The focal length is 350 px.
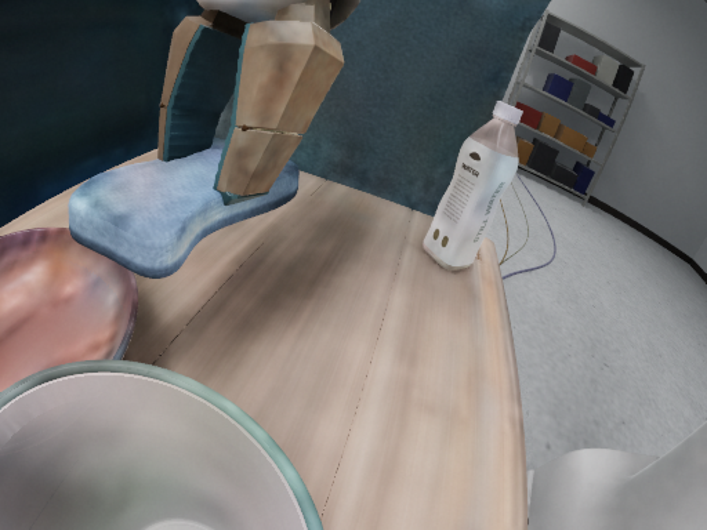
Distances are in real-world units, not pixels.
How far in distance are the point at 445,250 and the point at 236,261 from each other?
0.794 ft

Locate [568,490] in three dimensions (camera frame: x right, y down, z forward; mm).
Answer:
(340, 357, 397)

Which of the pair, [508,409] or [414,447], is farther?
[508,409]

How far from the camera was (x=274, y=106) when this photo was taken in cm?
13.4

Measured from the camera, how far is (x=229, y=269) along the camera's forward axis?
32.2 centimetres

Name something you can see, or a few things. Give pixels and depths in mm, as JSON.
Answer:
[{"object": "blue grey sponge", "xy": [167, 198], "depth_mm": 137}, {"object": "white water bottle", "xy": [467, 188], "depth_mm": 374}]

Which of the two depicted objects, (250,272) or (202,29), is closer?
(202,29)

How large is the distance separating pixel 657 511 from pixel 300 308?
49.6 cm

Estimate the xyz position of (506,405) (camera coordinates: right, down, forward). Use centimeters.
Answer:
(13.3, 12.2, 26.8)

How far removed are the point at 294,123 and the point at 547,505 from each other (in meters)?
0.622

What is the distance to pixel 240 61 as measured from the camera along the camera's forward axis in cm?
12.7

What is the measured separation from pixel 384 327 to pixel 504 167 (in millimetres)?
215

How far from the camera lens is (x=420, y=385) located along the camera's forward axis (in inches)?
10.51

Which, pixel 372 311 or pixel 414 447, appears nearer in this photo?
pixel 414 447

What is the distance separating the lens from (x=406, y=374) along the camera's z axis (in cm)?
27.4

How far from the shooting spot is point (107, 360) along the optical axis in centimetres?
8.1

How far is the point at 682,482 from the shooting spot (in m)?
0.216

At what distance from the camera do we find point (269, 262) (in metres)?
0.347
